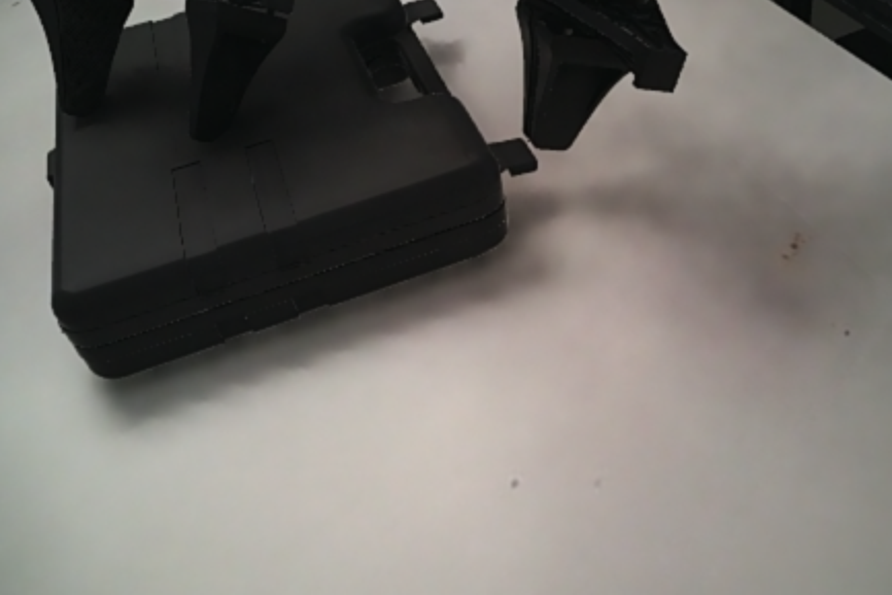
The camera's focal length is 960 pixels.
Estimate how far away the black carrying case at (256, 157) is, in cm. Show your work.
Physical size ≈ 20.5 cm
Opposite edges: (54, 227), (448, 91)
Size in pixels = √((448 − 54)² + (227 − 91)²) = 417 px
Distance = focal length × physical size ÷ size in pixels = 960 × 20.5 ÷ 417 = 47.2 cm
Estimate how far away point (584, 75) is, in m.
0.49
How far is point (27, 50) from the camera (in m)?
0.72
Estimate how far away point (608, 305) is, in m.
0.46
